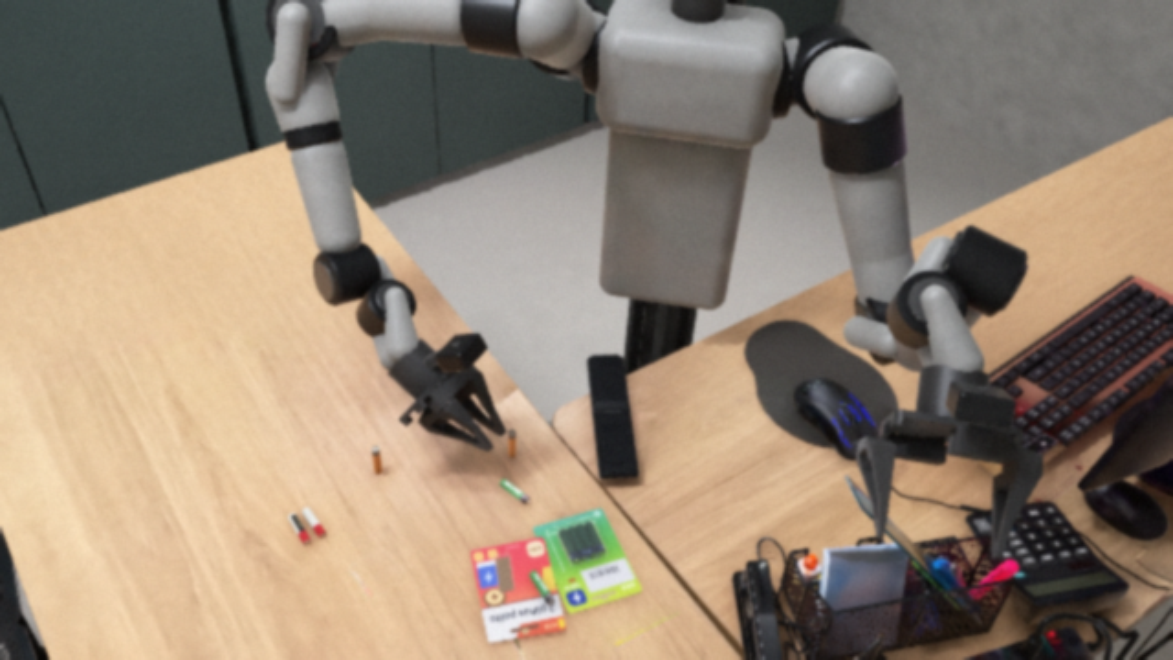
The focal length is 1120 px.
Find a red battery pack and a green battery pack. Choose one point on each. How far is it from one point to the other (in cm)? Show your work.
Red battery pack: pixel (517, 609), depth ≈ 123.5 cm
Green battery pack: pixel (587, 580), depth ≈ 126.7 cm
Gap in the image plane ≈ 8.1 cm
Depth gap = 126.7 - 123.5 = 3.2 cm
Distance = sqrt(gap in the image plane^2 + depth gap^2) = sqrt(8.1^2 + 3.2^2) = 8.7 cm
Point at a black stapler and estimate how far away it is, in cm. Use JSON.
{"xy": [748, 582], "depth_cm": 121.3}
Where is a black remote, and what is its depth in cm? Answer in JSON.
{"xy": [611, 402], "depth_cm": 143.5}
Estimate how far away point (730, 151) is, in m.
1.296
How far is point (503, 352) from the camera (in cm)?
254.2
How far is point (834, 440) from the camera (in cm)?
140.4
